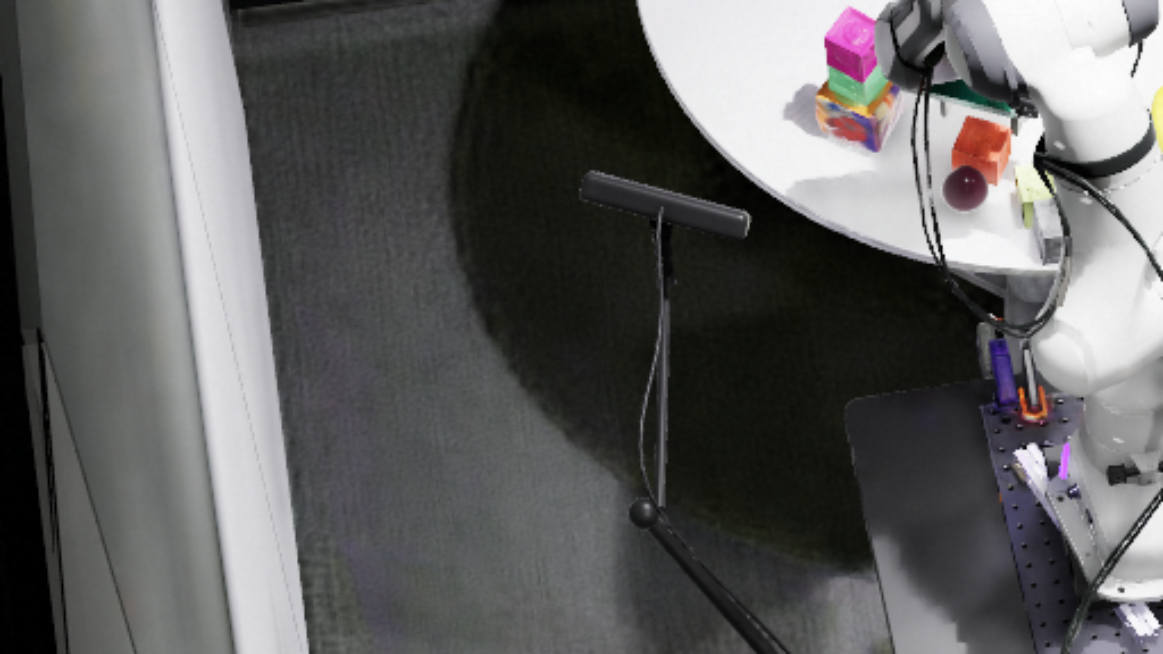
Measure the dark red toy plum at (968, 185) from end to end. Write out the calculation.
Physical span ≈ 5.5 cm
Edges: (948, 206), (982, 172)
Apparent span = √((982 − 948)² + (206 − 172)²) = 48 px
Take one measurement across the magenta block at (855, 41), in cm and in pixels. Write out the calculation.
Physical span ≈ 7.1 cm
Edges: (840, 70), (869, 16)
Apparent span = √((869 − 840)² + (70 − 16)²) = 61 px
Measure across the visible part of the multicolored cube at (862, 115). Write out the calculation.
Physical span ≈ 9.5 cm
Edges: (815, 112), (896, 118)
Apparent span = √((896 − 815)² + (118 − 112)²) = 81 px
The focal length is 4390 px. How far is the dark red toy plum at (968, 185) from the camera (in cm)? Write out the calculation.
Distance from the camera = focal length × physical span ÷ apparent span = 4390 × 5.5 ÷ 48 = 503.0 cm
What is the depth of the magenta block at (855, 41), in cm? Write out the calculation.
Distance from the camera = focal length × physical span ÷ apparent span = 4390 × 7.1 ÷ 61 = 511.0 cm
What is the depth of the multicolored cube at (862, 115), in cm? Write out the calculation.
Distance from the camera = focal length × physical span ÷ apparent span = 4390 × 9.5 ÷ 81 = 514.9 cm
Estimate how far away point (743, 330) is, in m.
5.917
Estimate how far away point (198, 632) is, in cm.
370.7
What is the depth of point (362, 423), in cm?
586.5
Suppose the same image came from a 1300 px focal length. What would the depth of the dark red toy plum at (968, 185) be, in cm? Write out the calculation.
Distance from the camera = focal length × physical span ÷ apparent span = 1300 × 5.5 ÷ 48 = 149.0 cm
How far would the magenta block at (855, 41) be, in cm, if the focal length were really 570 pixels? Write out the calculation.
Distance from the camera = focal length × physical span ÷ apparent span = 570 × 7.1 ÷ 61 = 66.3 cm
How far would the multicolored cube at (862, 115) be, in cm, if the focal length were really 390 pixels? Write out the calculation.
Distance from the camera = focal length × physical span ÷ apparent span = 390 × 9.5 ÷ 81 = 45.7 cm
